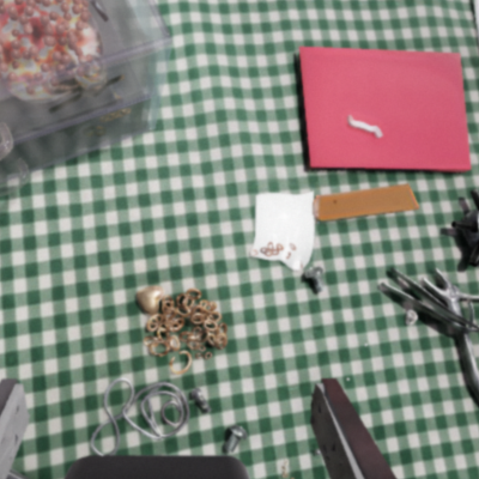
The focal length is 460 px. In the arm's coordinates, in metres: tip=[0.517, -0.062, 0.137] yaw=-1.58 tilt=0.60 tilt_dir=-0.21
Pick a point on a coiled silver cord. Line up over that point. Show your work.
Coiled silver cord: pixel (140, 392)
Where the gripper would land: (141, 371)
Offset right in the image ~ 0.000 m
Offset up in the image ~ -0.012 m
Image right, in the arm's axes = (cos(yaw), sin(yaw)) = (cos(-1.58), sin(-1.58)) = (-0.009, -1.000)
Image up, in the arm's axes = (-sin(yaw), cos(yaw)) = (1.000, -0.009)
Move = offset right * image right + offset up * image up = 0.000 * (-0.009, -1.000) + (-0.012) * (1.000, -0.009) = (-0.012, 0.000) m
New position = tip + move = (0.517, -0.062) + (-0.012, 0.000) = (0.505, -0.062) m
Distance to move = sqrt((-0.012)**2 + 0.000**2) = 0.012 m
Lined up before moving (within 0.02 m)? 0.012 < 0.02, so yes
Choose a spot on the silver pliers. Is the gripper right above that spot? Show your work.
Silver pliers: pixel (453, 295)
Where the gripper would land: (141, 371)
Offset right in the image ~ 0.206 m
Offset up in the image ~ 0.048 m
Image right, in the arm's axes = (cos(yaw), sin(yaw)) = (cos(-1.58), sin(-1.58)) = (-0.009, -1.000)
Image up, in the arm's axes = (-sin(yaw), cos(yaw)) = (1.000, -0.009)
Move = offset right * image right + offset up * image up = 0.206 * (-0.009, -1.000) + 0.048 * (1.000, -0.009) = (0.046, -0.206) m
New position = tip + move = (0.517, -0.062) + (0.046, -0.206) = (0.563, -0.268) m
Distance to move = sqrt(0.046**2 + (-0.206)**2) = 0.211 m
Lined up (within 0.02 m)? 0.211 >= 0.02, so no
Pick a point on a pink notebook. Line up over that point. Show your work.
Pink notebook: pixel (412, 108)
Where the gripper would land: (141, 371)
Offset right in the image ~ 0.188 m
Offset up in the image ~ 0.181 m
Image right, in the arm's axes = (cos(yaw), sin(yaw)) = (cos(-1.58), sin(-1.58)) = (-0.009, -1.000)
Image up, in the arm's axes = (-sin(yaw), cos(yaw)) = (1.000, -0.009)
Move = offset right * image right + offset up * image up = 0.188 * (-0.009, -1.000) + 0.181 * (1.000, -0.009) = (0.179, -0.190) m
New position = tip + move = (0.517, -0.062) + (0.179, -0.190) = (0.696, -0.252) m
Distance to move = sqrt(0.179**2 + (-0.190)**2) = 0.261 m
Lined up before moving (within 0.02 m)? 0.261 >= 0.02, so no
